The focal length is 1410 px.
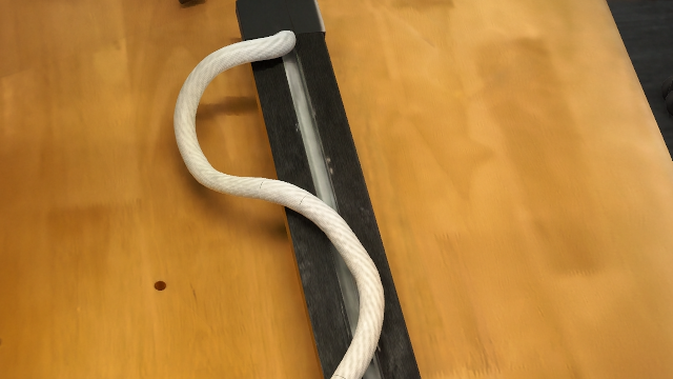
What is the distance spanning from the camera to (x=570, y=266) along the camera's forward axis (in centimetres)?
112.9

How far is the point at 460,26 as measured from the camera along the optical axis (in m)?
1.302

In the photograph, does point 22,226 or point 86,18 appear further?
point 86,18

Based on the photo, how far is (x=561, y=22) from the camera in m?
1.315

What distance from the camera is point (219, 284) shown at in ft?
3.590

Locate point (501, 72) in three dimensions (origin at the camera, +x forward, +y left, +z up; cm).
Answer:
(126.7, -14.8, 10.5)

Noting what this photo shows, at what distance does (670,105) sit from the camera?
2243 mm

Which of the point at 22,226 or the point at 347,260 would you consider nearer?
the point at 347,260

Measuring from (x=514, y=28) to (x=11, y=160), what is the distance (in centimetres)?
47.3

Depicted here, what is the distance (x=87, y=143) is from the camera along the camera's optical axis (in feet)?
3.867

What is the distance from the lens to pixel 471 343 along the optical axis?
1075 mm

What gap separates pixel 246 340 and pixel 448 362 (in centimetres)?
15.3

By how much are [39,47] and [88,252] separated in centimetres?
23.4

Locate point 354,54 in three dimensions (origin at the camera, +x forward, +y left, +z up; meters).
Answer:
(1.269, -0.017, 0.122)

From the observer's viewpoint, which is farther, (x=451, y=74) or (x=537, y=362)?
(x=451, y=74)

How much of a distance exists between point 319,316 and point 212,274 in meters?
0.124

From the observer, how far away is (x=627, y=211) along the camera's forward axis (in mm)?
1171
